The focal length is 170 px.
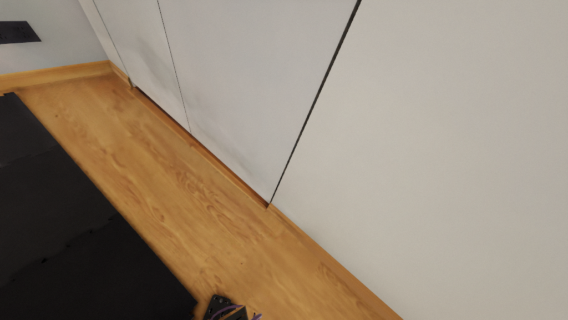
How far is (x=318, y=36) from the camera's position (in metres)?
0.307

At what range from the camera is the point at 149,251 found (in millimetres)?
623

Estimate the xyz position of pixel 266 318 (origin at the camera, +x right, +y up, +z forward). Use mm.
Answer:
(-63, -572, 604)

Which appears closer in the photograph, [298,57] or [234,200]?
[298,57]

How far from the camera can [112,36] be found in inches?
35.44

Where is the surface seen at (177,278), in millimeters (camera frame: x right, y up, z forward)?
(-388, -431, 611)

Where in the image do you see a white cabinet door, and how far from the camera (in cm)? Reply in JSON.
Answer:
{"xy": [138, 35], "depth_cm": 71.5}

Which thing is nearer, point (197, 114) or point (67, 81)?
point (197, 114)

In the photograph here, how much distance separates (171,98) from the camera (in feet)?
2.830

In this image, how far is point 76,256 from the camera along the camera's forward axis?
0.563m

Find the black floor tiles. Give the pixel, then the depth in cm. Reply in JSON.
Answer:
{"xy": [29, 230], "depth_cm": 57.9}

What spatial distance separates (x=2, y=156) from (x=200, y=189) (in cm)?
78.1

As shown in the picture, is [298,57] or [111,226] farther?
[111,226]

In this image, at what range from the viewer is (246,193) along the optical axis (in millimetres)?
872

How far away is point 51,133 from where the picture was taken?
0.818m

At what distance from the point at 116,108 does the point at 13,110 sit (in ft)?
1.249

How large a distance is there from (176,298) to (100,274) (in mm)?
262

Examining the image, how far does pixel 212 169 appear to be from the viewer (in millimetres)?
910

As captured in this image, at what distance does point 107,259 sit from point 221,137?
1.906 feet
